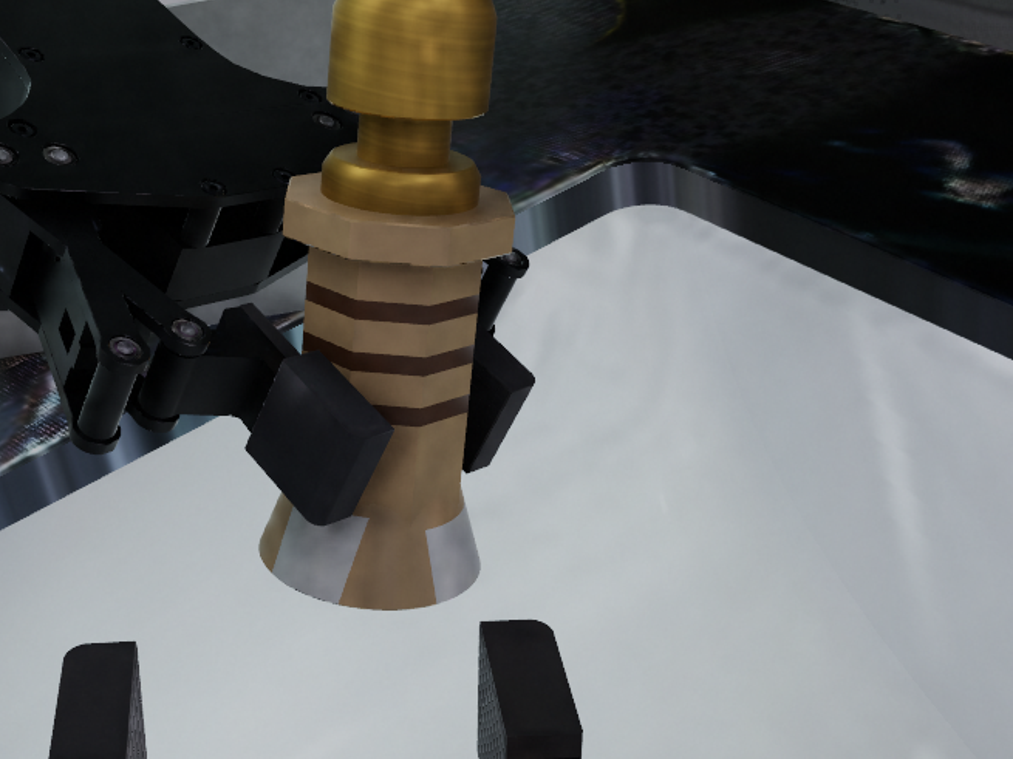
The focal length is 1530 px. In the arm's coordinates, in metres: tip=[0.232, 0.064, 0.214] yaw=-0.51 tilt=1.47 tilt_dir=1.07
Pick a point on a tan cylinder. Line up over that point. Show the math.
Tan cylinder: pixel (412, 316)
Where the gripper would land: below the image
Error right in the image ≈ 0.020 m
Error up in the image ≈ 0.069 m
Image right, in the arm's axes = (cos(yaw), sin(yaw)) = (cos(-0.51), sin(-0.51)) = (0.873, -0.488)
Image up, in the arm's axes = (-sin(yaw), cos(yaw)) = (0.488, 0.873)
Move = error right · image right + error up · image up = 0.020 · (0.873, -0.488) + 0.069 · (0.488, 0.873) = (0.051, 0.050) m
New position = tip + move = (0.232, 0.064) + (0.051, 0.050) = (0.283, 0.114) m
Distance to move = √(0.051² + 0.050²) = 0.071 m
Lined up already (within 0.02 m)? 0.071 ≥ 0.02, so no
